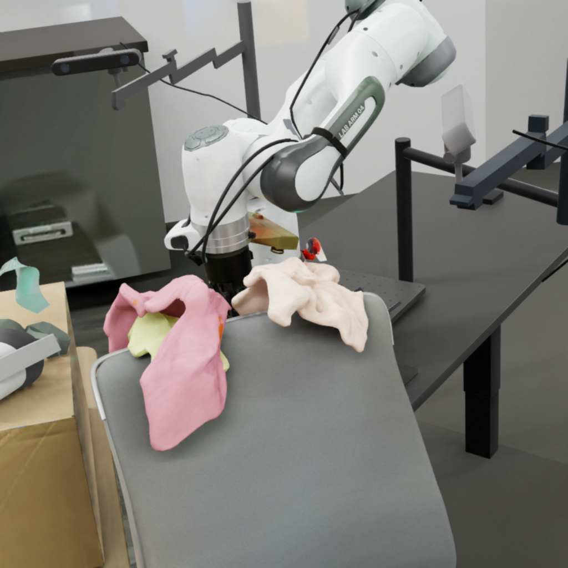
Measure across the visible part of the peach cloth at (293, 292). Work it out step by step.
True size ≈ 18.4 cm
Edges: (244, 277), (366, 315)
Apparent size = √((366 − 244)² + (315 − 277)²) = 128 px
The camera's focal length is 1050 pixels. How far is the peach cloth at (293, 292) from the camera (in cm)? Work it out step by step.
Depth = focal length × true size ÷ apparent size = 1050 × 18.4 ÷ 128 = 150.9 cm
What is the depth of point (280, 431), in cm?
145.4
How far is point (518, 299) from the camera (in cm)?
212.6
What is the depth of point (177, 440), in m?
1.341
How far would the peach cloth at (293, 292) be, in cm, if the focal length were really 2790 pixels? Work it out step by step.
Depth = focal length × true size ÷ apparent size = 2790 × 18.4 ÷ 128 = 401.1 cm
